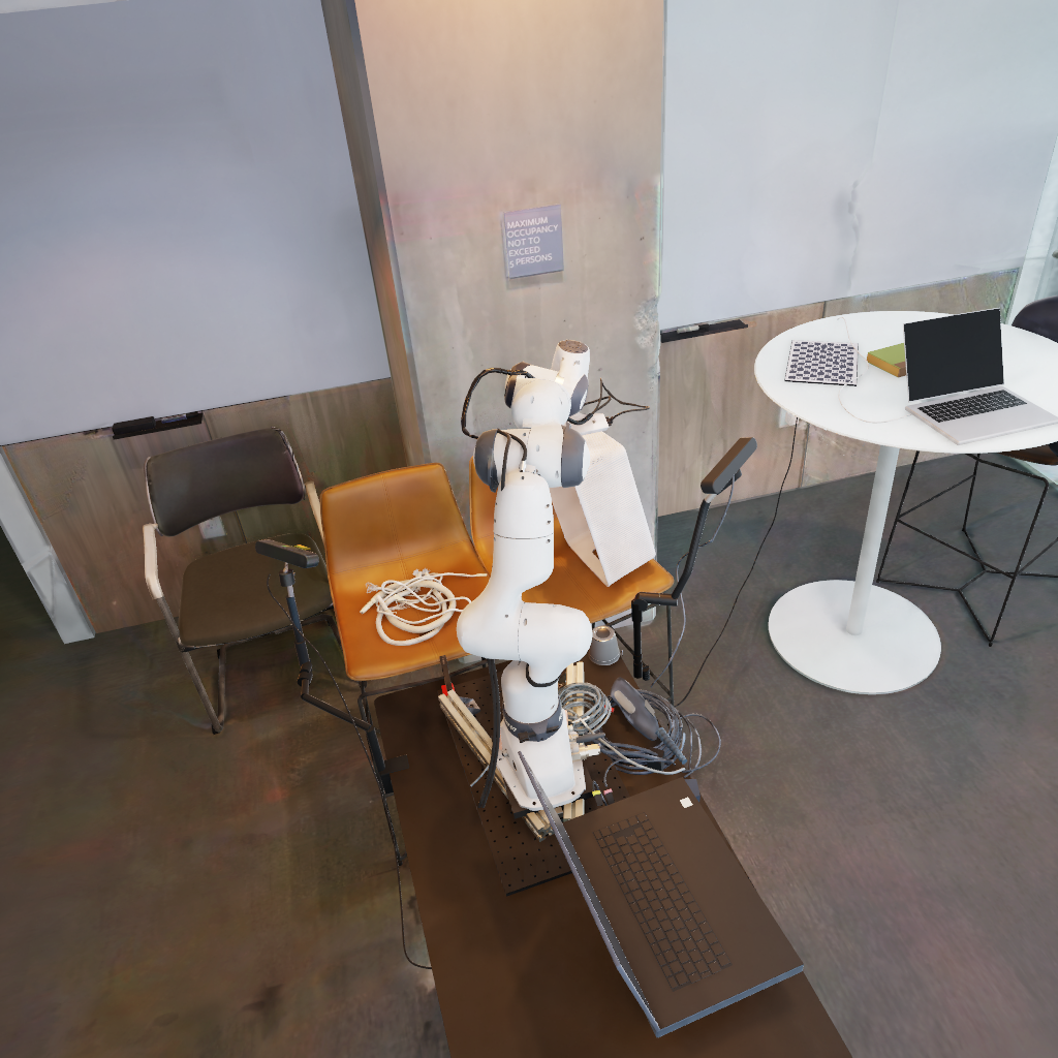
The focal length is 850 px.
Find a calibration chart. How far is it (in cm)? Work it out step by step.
Location: (841, 361)
Endpoints: (788, 360), (857, 364)
Apparent size = √((857 − 788)² + (364 − 360)²) = 69 px
Real size ≈ 20.0 cm
Depth = focal length × real size / apparent size = 850 × 20.0 / 69 = 246.4 cm
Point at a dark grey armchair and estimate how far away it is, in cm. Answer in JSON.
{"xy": [235, 580], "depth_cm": 290.9}
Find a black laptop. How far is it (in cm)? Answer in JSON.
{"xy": [727, 940], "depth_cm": 139.0}
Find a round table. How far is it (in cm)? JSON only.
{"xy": [890, 658], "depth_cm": 298.5}
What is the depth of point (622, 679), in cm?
197.2
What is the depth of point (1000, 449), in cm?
213.7
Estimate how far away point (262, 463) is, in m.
2.950
